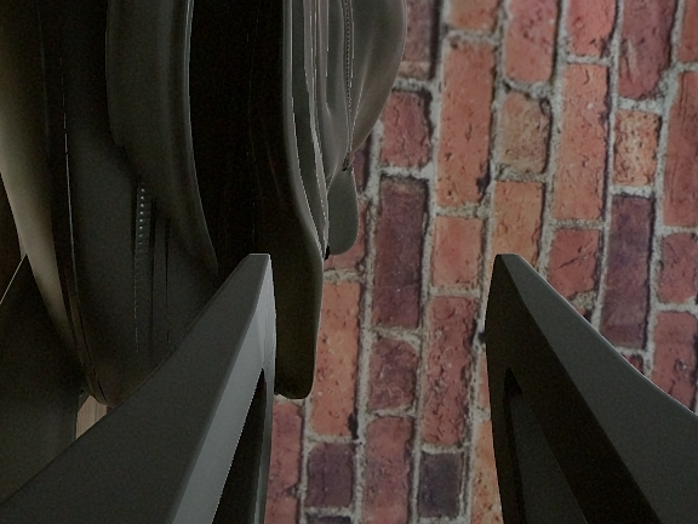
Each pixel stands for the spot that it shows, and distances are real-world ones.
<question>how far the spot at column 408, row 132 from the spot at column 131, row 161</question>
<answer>715 millimetres.</answer>
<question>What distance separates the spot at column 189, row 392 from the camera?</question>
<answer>72 millimetres.</answer>
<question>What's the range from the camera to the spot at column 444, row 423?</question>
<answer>1033 millimetres.</answer>
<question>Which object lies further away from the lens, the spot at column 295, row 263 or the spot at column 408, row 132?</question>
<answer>The spot at column 408, row 132.</answer>
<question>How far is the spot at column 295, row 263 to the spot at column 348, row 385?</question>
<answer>715 millimetres.</answer>
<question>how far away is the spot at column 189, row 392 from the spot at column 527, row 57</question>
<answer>940 millimetres.</answer>
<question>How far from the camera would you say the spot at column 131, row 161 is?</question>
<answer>276 millimetres.</answer>
